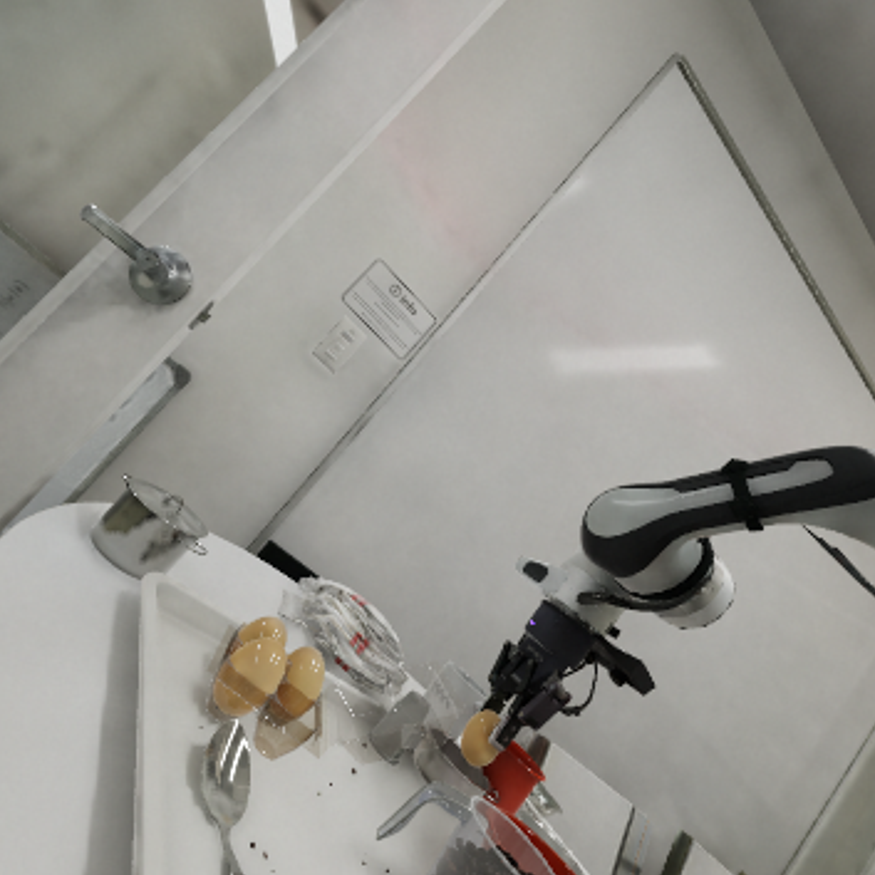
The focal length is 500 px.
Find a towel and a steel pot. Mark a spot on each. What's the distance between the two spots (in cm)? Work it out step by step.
Towel: pixel (340, 593), depth: about 76.2 cm
Steel pot: pixel (127, 529), depth: about 49.1 cm
Difference across the image: about 23.8 cm
Depth difference = 76.2 - 49.1 = 27.1 cm
Straight-line distance = sqrt(difference across the image^2 + depth difference^2) = sqrt(23.8^2 + 27.1^2) = 36.1 cm
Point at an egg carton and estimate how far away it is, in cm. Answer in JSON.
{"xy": [360, 727], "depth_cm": 45.5}
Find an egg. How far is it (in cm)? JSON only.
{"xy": [263, 660], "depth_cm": 39.0}
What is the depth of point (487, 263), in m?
1.259
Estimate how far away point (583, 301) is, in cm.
135.3
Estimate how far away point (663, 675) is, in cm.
160.6
